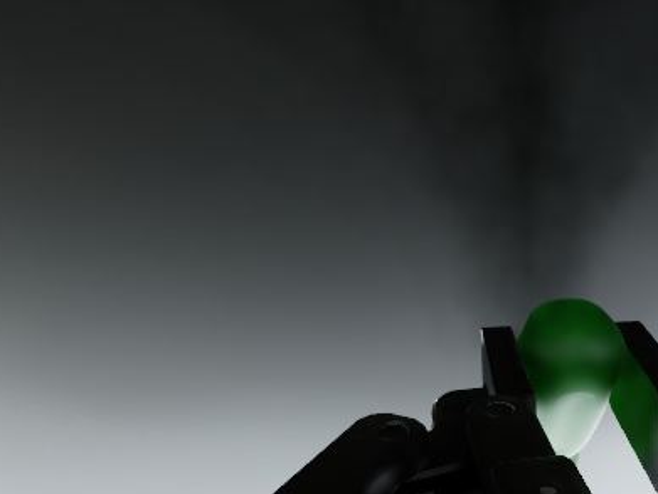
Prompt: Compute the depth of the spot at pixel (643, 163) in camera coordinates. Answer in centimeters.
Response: 14.2 cm

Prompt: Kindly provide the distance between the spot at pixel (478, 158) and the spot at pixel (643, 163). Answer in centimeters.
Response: 3.4 cm

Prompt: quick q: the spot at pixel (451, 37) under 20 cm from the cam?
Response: yes

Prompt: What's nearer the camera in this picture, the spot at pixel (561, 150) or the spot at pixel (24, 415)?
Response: the spot at pixel (561, 150)

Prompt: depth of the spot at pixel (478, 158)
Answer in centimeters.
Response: 14.3 cm

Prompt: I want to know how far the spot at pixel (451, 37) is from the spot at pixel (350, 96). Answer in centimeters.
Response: 2.2 cm

